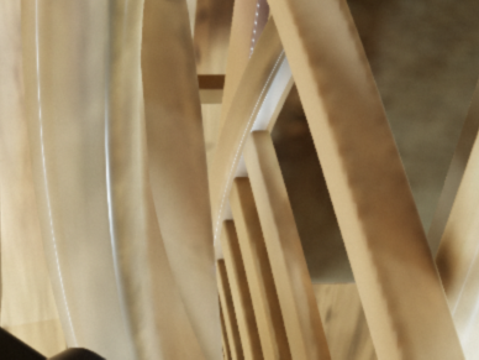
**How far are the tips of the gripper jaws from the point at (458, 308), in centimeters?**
35.2 centimeters, roughly.

